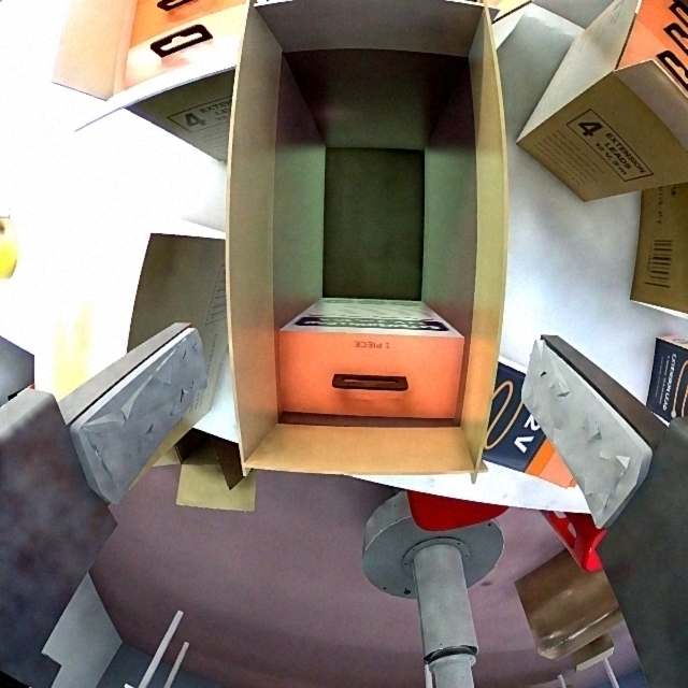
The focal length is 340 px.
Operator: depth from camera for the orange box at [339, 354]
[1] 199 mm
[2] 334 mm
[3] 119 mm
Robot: 1
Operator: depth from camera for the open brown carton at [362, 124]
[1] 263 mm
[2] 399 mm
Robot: 1
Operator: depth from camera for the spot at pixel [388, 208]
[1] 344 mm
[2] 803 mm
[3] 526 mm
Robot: 1
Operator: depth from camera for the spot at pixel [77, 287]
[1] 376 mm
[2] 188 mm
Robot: 2
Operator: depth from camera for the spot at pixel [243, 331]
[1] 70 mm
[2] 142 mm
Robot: 2
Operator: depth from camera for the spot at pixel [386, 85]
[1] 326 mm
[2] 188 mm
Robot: 2
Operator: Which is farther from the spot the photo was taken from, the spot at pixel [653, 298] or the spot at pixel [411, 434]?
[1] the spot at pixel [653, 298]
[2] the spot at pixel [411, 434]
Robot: 1
